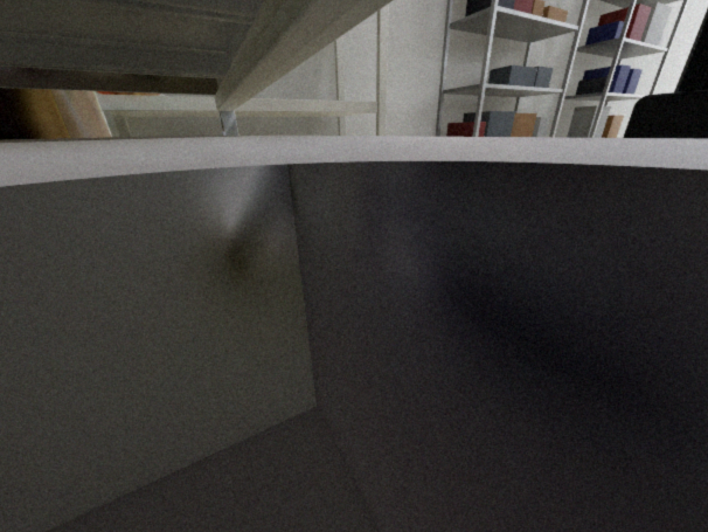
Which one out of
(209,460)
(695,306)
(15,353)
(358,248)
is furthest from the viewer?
(209,460)

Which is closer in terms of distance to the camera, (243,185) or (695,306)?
(695,306)

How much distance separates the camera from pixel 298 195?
18.3 cm

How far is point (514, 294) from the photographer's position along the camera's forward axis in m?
0.061

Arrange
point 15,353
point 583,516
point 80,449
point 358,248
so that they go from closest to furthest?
point 583,516
point 358,248
point 15,353
point 80,449

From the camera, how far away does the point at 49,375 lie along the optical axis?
0.169 m

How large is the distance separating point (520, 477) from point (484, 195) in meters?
0.071

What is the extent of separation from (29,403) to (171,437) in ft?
0.292

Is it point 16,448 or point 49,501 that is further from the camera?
point 49,501

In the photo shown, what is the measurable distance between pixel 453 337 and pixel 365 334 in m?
0.063

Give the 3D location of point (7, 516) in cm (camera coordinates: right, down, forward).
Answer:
(-22.5, 16.3, 18.7)

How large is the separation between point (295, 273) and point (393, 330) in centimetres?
12.6

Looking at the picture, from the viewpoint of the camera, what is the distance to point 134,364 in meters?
0.189

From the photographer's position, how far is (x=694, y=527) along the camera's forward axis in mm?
43

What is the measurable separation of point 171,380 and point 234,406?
58mm

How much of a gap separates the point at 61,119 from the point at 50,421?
59.4 centimetres

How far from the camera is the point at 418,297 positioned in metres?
0.092

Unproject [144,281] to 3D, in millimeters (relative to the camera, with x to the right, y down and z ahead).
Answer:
(-127, 9, 174)

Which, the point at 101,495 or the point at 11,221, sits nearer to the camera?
the point at 11,221

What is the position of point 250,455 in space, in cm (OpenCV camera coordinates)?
(-8.9, 16.4, 24.6)

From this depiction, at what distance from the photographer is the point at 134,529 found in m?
0.203

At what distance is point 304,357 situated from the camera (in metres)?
0.256

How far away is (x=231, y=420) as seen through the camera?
244 mm
